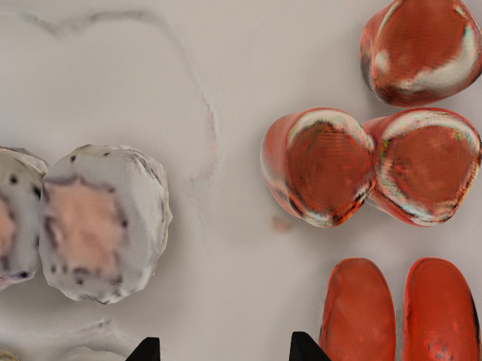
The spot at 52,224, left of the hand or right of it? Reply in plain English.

With the gripper as reference, the spot at 52,224 sits to the left.

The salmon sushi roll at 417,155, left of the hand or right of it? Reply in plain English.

With the gripper as reference, the salmon sushi roll at 417,155 sits to the right.

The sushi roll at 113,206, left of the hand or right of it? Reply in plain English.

With the gripper as reference, the sushi roll at 113,206 sits to the left.

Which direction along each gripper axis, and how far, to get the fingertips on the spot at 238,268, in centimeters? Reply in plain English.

The TCP reaches the spot at 238,268 after a tool-frame translation of 0.4 centimeters to the right, 2.6 centimeters down and 7.0 centimeters forward.

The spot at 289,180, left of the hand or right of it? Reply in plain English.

With the gripper as reference, the spot at 289,180 sits to the right.

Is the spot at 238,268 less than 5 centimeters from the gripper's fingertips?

nope

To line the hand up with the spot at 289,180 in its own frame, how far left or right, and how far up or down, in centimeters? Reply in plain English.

To line the gripper up with the spot at 289,180 in its own frame, it should move 1.9 centimeters to the right and 1.7 centimeters up.

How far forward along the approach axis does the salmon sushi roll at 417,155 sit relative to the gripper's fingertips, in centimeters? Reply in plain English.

Along the tool axis, the salmon sushi roll at 417,155 sits beyond the tool tip by 5.5 centimeters.

